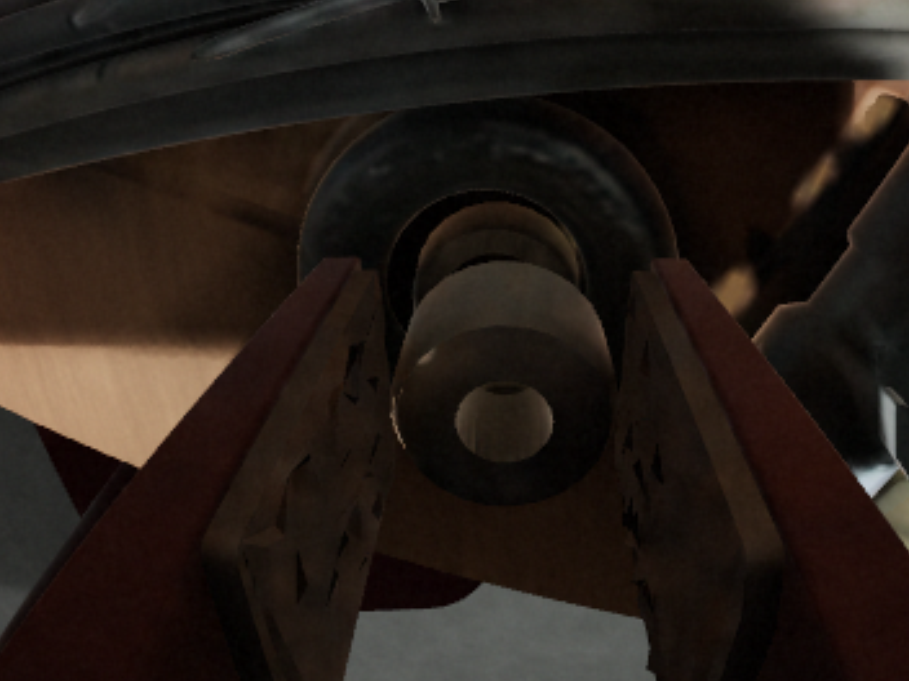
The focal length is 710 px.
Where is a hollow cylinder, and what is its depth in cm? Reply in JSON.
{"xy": [525, 344], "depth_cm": 6.3}
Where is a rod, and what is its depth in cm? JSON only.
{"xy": [889, 6], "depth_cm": 7.2}
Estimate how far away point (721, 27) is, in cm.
7.6
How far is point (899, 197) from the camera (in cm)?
8.0
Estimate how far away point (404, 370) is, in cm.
6.5
